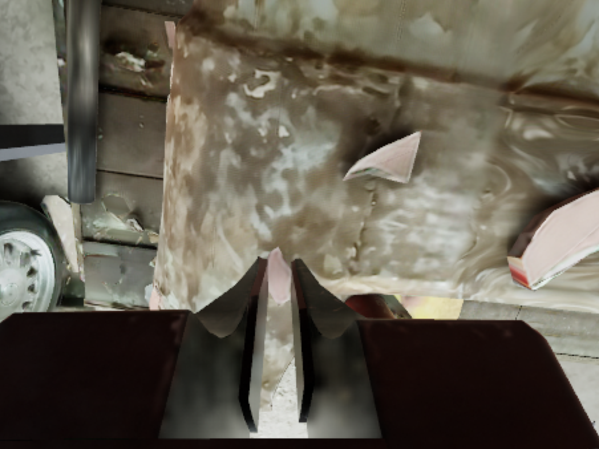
Prompt: Am I right that the pointed pink chip located at (x=380, y=165) is closer to the camera than the point at (x=174, y=169), or not?
Options: No | Yes
Response: Yes

Prompt: The point at (x=448, y=209) is less than 40 cm from camera, true?
Options: Yes | No
Response: Yes

Prompt: What is the distance between the camera and the point at (x=205, y=271)?
Options: 12.9 cm | 19.4 cm | 29.1 cm | 8.6 cm
Response: 19.4 cm

Prompt: If I drew a straight line from the point at (x=11, y=299) to the pointed pink chip located at (x=380, y=165), how long would it be?
Options: 183.5 cm | 127.9 cm
Response: 127.9 cm

Prompt: Determine whether the point at (x=411, y=308) or the point at (x=83, y=169) is closer to the camera.
Options: the point at (x=83, y=169) | the point at (x=411, y=308)
Response: the point at (x=83, y=169)

Prompt: From where this photo was taken, how far away is the point at (x=335, y=125)?
Options: 8.6 cm | 16.6 cm
Response: 16.6 cm

Prompt: At what distance from the camera does the point at (x=11, y=299) appear?
Options: 51.4 cm | 96.3 cm
Response: 96.3 cm

